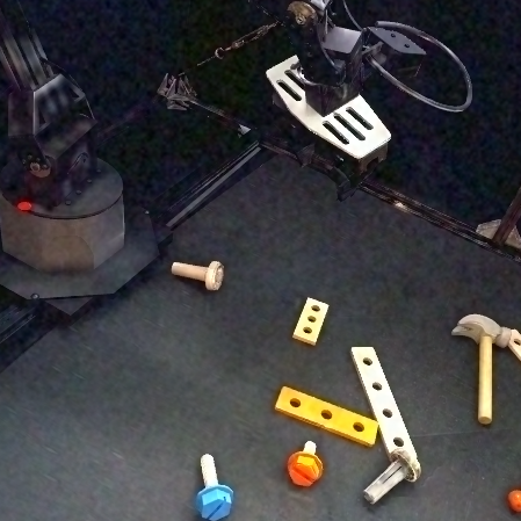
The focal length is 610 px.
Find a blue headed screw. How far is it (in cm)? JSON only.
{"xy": [208, 506], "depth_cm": 51.5}
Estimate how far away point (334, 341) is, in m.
0.73
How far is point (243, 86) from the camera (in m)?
1.01
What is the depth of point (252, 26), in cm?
94.5
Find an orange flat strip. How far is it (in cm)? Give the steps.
Pixel: (342, 418)
Endpoints: (278, 397), (375, 435)
Apparent size = √((375 - 278)² + (435 - 397)²) = 104 px
Physical size ≈ 10.9 cm
Depth = focal length × physical size / apparent size = 610 × 10.9 / 104 = 63.9 cm
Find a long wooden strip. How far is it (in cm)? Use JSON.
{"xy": [390, 433], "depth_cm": 64.5}
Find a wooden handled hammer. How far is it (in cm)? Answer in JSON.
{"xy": [476, 328], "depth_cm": 78.7}
